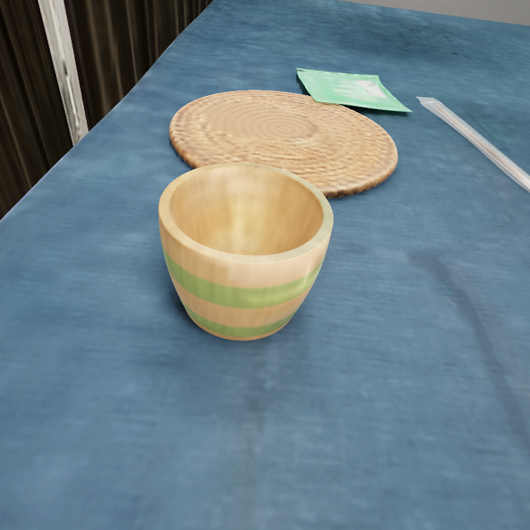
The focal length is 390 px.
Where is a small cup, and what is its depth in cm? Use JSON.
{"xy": [217, 224], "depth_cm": 15.9}
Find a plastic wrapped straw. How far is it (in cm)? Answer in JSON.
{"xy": [431, 104], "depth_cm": 35.1}
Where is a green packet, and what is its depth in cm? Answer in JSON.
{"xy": [341, 92], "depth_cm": 33.9}
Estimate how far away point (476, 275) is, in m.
0.188
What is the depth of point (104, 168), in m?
0.224
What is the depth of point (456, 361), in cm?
14.9
